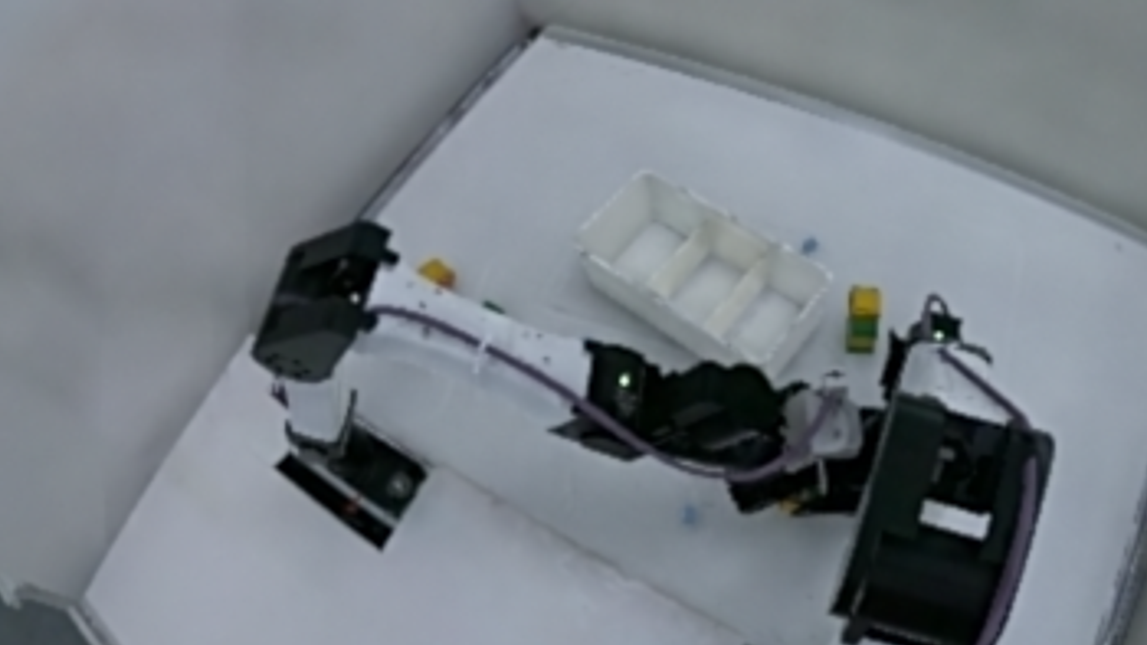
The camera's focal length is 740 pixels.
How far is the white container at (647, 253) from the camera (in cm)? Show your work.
Physical size ≈ 29.4 cm
Edge pixels: (597, 214), (806, 337)
Size in the image = √((806 − 597)² + (337 − 214)²) = 243 px
Distance from the camera = focal length × physical size / size in the image = 740 × 29.4 / 243 = 89.5 cm
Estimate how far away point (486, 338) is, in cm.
51.6
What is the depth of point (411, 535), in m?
0.82
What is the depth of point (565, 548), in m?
0.79
